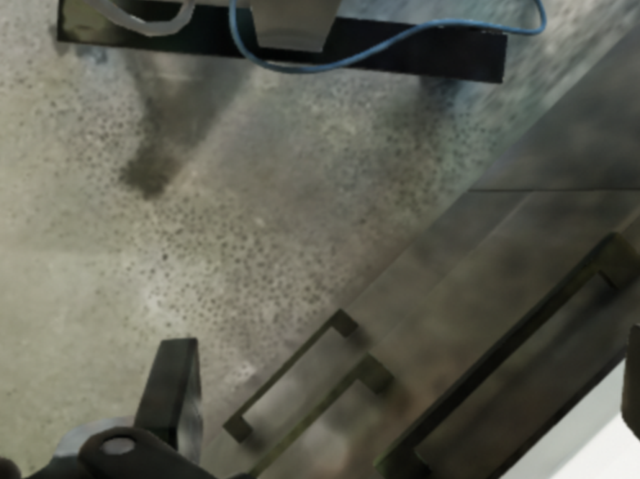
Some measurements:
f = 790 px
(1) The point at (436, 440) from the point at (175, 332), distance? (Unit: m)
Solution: 0.76 meters
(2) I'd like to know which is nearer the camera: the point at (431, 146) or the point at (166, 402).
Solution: the point at (166, 402)
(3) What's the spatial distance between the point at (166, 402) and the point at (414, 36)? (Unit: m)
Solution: 1.03 meters
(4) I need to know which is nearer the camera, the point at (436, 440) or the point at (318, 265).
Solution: the point at (436, 440)
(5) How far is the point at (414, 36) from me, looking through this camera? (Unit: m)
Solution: 1.10 meters
